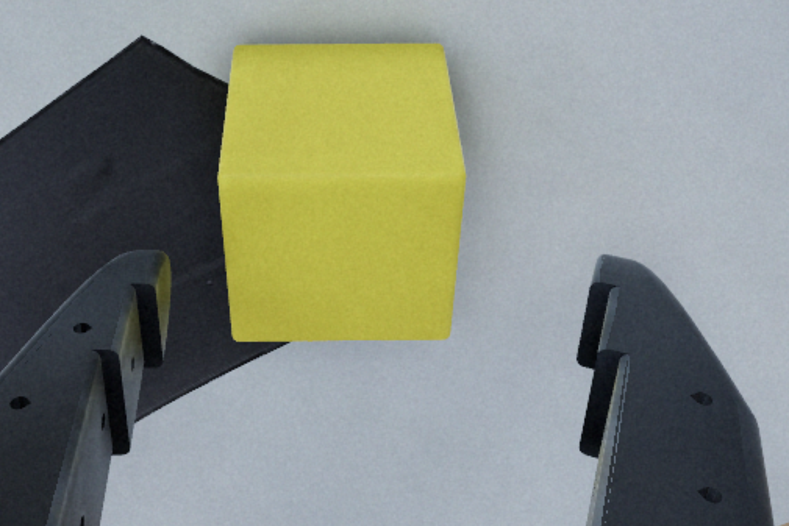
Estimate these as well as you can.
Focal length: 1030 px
the yellow cube at [375, 248] depth from viewpoint:
10.8cm
the yellow cube at [375, 248]_width:
2.4cm
